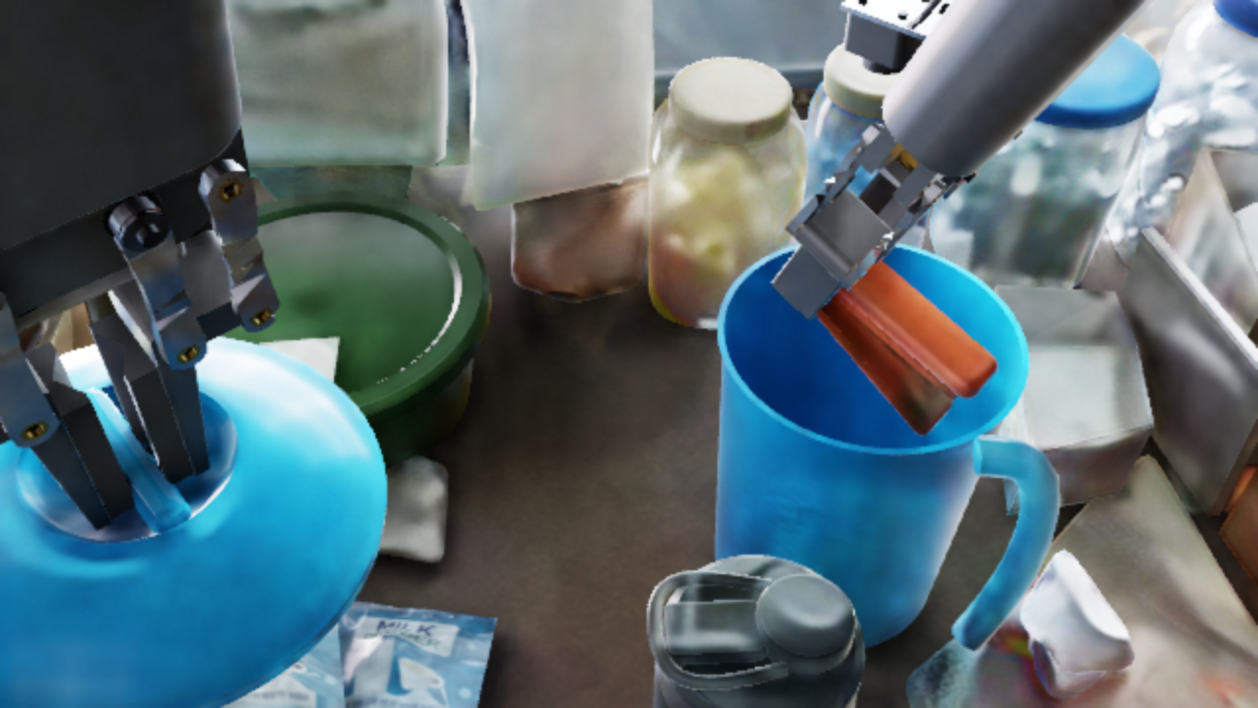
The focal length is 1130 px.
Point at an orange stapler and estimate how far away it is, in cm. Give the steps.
Location: (889, 337)
Edges: (866, 376), (942, 312)
Apparent size = sqrt((942 - 866)^2 + (376 - 312)^2) = 99 px
Actual size: about 4.4 cm
Distance = focal length * actual size / apparent size = 1130 * 4.4 / 99 = 50.2 cm
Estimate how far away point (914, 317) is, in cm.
47.0
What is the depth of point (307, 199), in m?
0.715
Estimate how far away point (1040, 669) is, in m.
0.549
